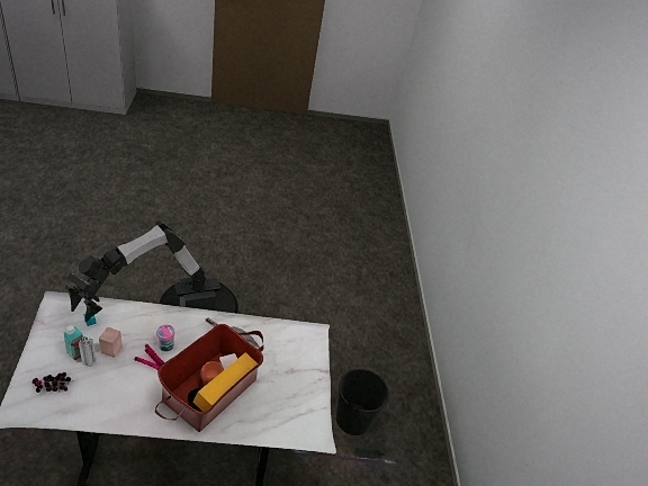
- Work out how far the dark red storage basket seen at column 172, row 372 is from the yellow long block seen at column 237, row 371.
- 0.8 ft
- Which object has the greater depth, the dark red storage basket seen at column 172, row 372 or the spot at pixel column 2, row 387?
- the spot at pixel column 2, row 387
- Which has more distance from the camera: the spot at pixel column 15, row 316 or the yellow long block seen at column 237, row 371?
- the spot at pixel column 15, row 316
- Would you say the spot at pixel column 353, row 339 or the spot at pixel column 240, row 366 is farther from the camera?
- the spot at pixel column 353, row 339
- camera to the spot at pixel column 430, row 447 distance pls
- 10.0 ft
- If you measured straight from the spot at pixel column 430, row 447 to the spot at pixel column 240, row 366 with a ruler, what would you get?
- 4.5 ft
